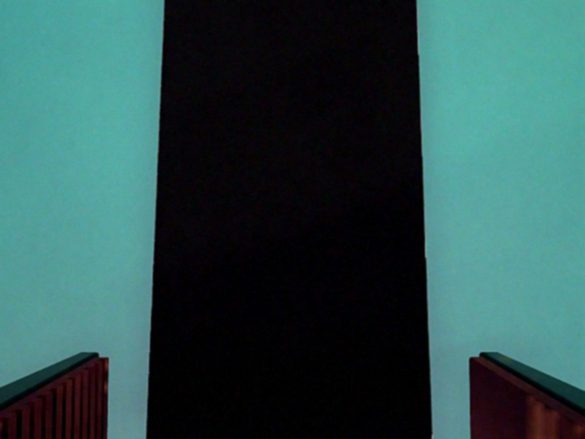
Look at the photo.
**Question:** Give the 3D distance separating the spot at pixel (351, 304) and the spot at pixel (371, 201). Use a full sentence.
**Answer:** The spot at pixel (351, 304) and the spot at pixel (371, 201) are 2.8cm apart.

**Question:** Which lies at the greater depth: the spot at pixel (25, 433) or the spot at pixel (171, 208)? Use a full sentence.
**Answer:** Comparing the spot at pixel (171, 208) and the spot at pixel (25, 433), the more distant object is the spot at pixel (171, 208).

**Question:** From this vantage point, how far off is the spot at pixel (196, 169)? Use a full sentence.
**Answer:** The image puts the spot at pixel (196, 169) at a depth of 13.9cm.

**Question:** Tell me the distance from the camera to the spot at pixel (308, 138). Use a full sentence.
**Answer:** The spot at pixel (308, 138) lies at roughly 14.0cm from the camera.

**Question:** Is the spot at pixel (182, 262) at less than 6cm from the camera?
**Answer:** no

**Question:** Find the distance between the spot at pixel (371, 201) and the camera. Use a full sentence.
**Answer:** The image puts the spot at pixel (371, 201) at a depth of 13.8cm.

**Question:** What depth does the camera see the spot at pixel (351, 304) at? Use a full sentence.
**Answer:** The spot at pixel (351, 304) appears at a camera distance of 13.4cm.

